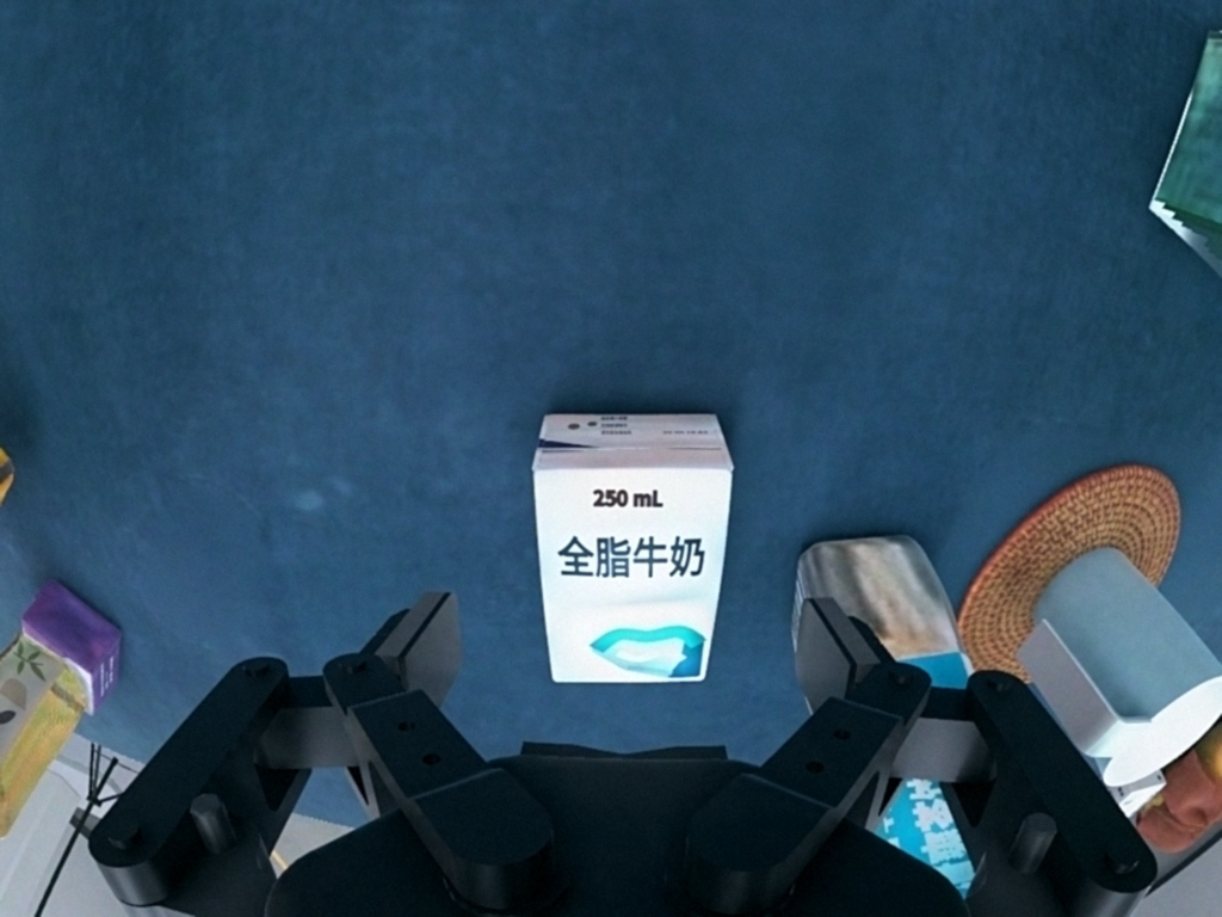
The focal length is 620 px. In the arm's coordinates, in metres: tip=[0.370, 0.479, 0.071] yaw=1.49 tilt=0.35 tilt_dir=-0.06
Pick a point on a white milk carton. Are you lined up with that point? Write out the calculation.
White milk carton: at (650, 539)
Spot straight below the gripper: (629, 502)
Gap right in the image ≈ 0.007 m
Gap up in the image ≈ -0.014 m
Image right, in the arm's axes = (cos(yaw), sin(yaw)) = (cos(1.49), sin(1.49)) = (0.081, 0.997)
Image up, in the arm's axes = (-sin(yaw), cos(yaw)) = (-0.997, 0.081)
Move = gap right * image right + gap up * image up = 0.007 * (0.081, 0.997) + (-0.014) * (-0.997, 0.081) = (0.015, 0.006) m
Goal = tip + move = (0.370, 0.479) + (0.015, 0.006) = (0.385, 0.485) m
Distance to move = sqrt(0.015^2 + 0.006^2) = 0.016 m
Lined up (within 0.02 m)? 0.016 < 0.02, so yes
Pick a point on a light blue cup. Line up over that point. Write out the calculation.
Light blue cup: at (1149, 657)
Spot straight below the gripper: (629, 502)
Gap right in the image ≈ 0.231 m
Gap up in the image ≈ -0.061 m
Image right, in the arm's axes = (cos(yaw), sin(yaw)) = (cos(1.49), sin(1.49)) = (0.081, 0.997)
Image up, in the arm's axes = (-sin(yaw), cos(yaw)) = (-0.997, 0.081)
Move = gap right * image right + gap up * image up = 0.231 * (0.081, 0.997) + (-0.061) * (-0.997, 0.081) = (0.080, 0.225) m
Goal = tip + move = (0.370, 0.479) + (0.080, 0.225) = (0.450, 0.704) m
Distance to move = sqrt(0.080^2 + 0.225^2) = 0.239 m
Lined up to begin with (within 0.02 m)? 0.239 >= 0.02, so no
